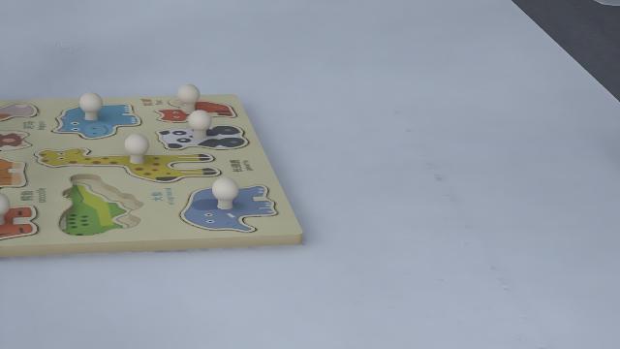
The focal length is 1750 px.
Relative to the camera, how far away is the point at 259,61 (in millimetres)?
1095

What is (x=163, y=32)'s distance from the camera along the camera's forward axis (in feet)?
3.79

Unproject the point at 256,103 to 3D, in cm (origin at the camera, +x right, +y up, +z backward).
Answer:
(-3.1, 4.1, -101.2)

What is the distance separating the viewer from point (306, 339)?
0.71 metres

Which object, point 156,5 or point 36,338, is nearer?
point 36,338

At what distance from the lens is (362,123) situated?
980mm

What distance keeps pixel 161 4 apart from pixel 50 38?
117 mm

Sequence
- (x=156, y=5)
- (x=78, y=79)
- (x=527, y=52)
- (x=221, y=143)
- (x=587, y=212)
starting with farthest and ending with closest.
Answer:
(x=156, y=5), (x=527, y=52), (x=78, y=79), (x=221, y=143), (x=587, y=212)

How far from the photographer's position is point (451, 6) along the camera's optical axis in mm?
1246

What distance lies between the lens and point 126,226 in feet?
2.67

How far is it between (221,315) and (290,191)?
15.6 centimetres

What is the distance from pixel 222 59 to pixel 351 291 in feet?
1.22

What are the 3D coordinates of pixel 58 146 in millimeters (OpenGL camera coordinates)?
(-131, 14, -910)

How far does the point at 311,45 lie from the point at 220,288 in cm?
40.6

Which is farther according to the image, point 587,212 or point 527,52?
point 527,52

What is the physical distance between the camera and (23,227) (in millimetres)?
800

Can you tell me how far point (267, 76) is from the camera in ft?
3.50
